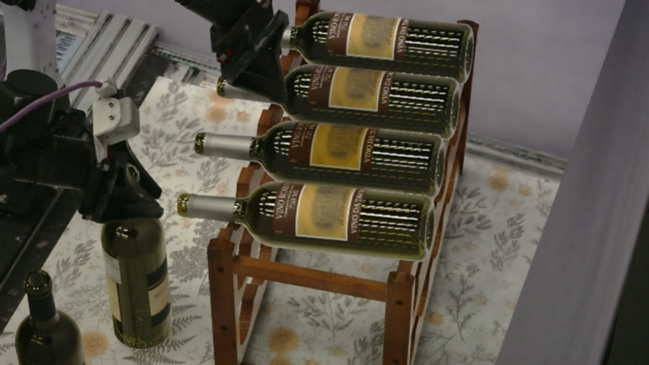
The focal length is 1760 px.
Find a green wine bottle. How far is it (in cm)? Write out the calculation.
Pixel: (126, 249)
Endpoints: (107, 287), (168, 281)
Span in the image = √((168 - 107)² + (287 - 281)²) = 61 px
Physical span ≈ 7.4 cm
Distance from the camera = focal length × physical span / span in the image = 1760 × 7.4 / 61 = 213.5 cm
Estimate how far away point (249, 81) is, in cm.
195.1
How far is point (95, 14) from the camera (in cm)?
260.6
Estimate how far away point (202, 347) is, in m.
2.205
